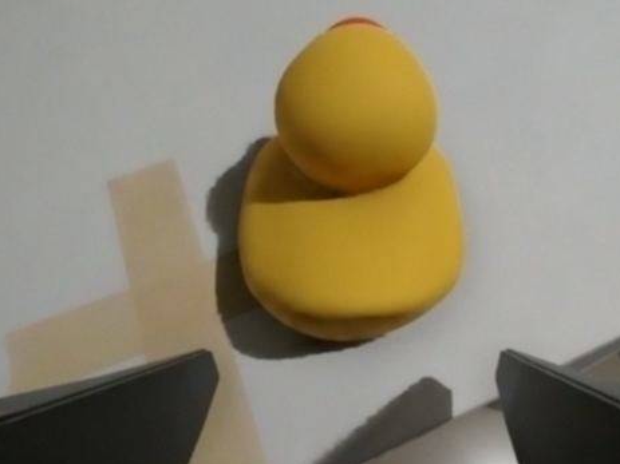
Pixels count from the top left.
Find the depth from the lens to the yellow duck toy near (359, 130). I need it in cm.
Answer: about 11.1 centimetres
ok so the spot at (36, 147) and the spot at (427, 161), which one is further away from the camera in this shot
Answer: the spot at (36, 147)
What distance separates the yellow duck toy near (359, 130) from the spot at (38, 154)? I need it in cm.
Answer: about 14.0 centimetres
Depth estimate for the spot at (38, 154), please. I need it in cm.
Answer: about 19.5 centimetres
